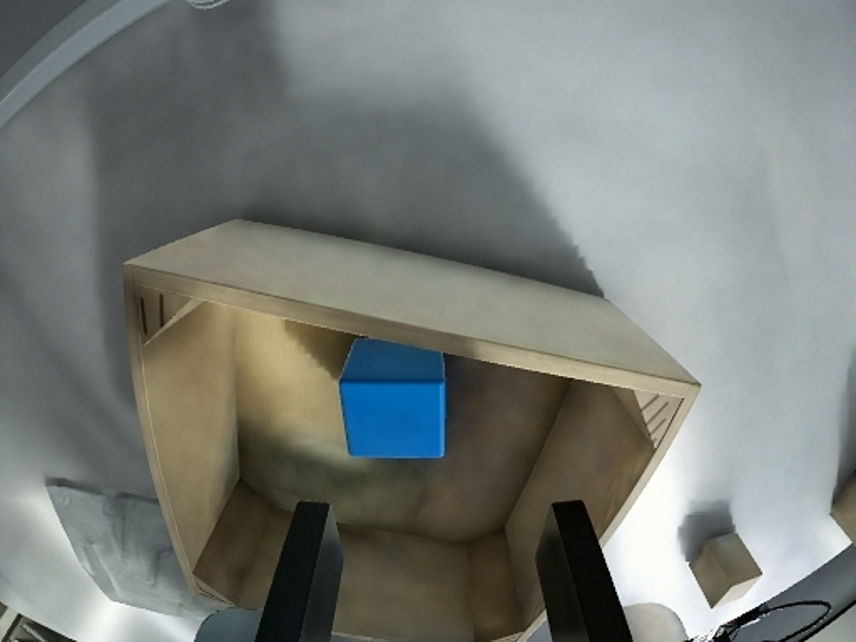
Input: In gripper-forward terms, how far away is the spot at pixel <577, 196> from the tips? (Unit: inches)
Output: 2.7 inches
Input: As viewed from the wrist camera, by how much is the spot at pixel <422, 163> above or below the gripper's line? (Unit: inches)
Output: 2.9 inches up
Input: State the lateral offset of the spot at pixel <422, 163> with respect to the gripper tips. (Unit: inches)
Output: 0.2 inches left
Input: What translation, sideways and vertical only, points the jaws at the spot at pixel <577, 196>? (Unit: inches)
Output: 1.8 inches right; 2.6 inches up
Input: Need the left-right offset of the spot at pixel <285, 473> wrt the fingertips. (Unit: inches)
Output: 2.5 inches left
Input: gripper pushed 4 inches where it points... still short of the spot at pixel <285, 473>? True or false?
Output: false
